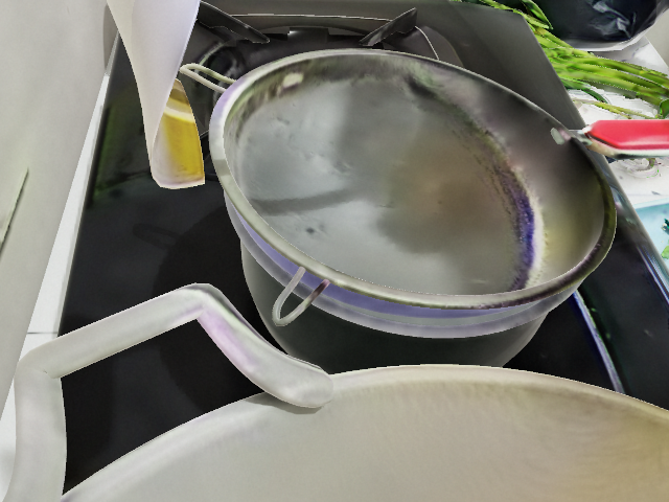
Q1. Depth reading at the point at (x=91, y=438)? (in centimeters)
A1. approx. 26.9 cm

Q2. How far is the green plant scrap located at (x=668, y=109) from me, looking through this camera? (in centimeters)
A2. approx. 66.9 cm

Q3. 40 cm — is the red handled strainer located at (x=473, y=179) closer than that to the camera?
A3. yes

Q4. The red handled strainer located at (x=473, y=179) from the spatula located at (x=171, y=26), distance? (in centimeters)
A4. approx. 18.8 cm

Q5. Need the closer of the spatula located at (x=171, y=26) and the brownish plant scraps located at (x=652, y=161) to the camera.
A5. the spatula

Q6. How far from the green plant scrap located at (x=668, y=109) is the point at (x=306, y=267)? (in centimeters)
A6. approx. 60.0 cm

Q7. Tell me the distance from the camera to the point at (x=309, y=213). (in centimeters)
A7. approx. 28.3 cm

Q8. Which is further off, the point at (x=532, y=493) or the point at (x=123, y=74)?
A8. the point at (x=123, y=74)

